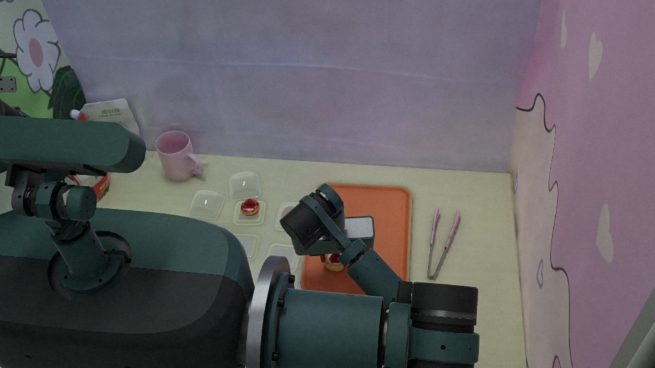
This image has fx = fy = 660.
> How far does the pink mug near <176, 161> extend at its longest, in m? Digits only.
0.12
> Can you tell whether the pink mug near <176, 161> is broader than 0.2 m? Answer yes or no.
No.
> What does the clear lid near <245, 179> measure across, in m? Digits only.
0.07
